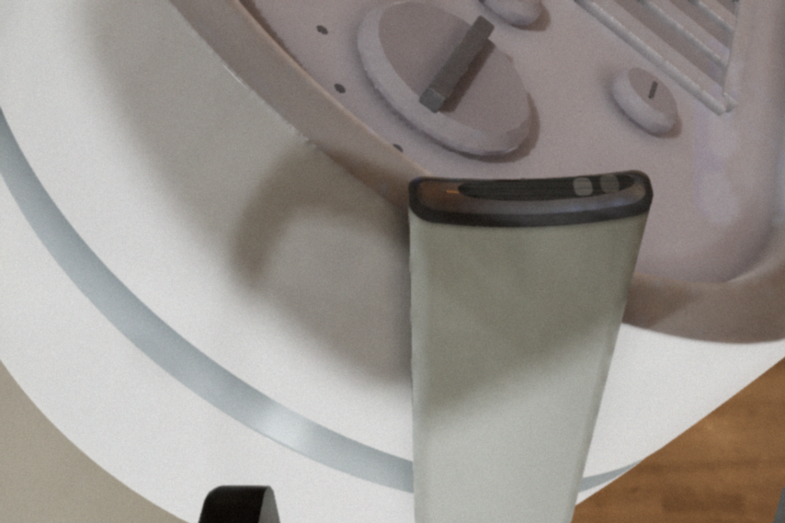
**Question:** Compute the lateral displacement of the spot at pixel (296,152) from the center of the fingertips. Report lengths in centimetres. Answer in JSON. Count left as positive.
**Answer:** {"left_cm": 3.1}

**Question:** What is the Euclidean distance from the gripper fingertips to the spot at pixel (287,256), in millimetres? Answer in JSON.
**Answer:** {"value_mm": 58}

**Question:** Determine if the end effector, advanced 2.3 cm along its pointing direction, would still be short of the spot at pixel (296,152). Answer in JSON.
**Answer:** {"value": true}

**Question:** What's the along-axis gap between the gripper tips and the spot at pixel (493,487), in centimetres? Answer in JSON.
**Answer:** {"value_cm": 4.1}

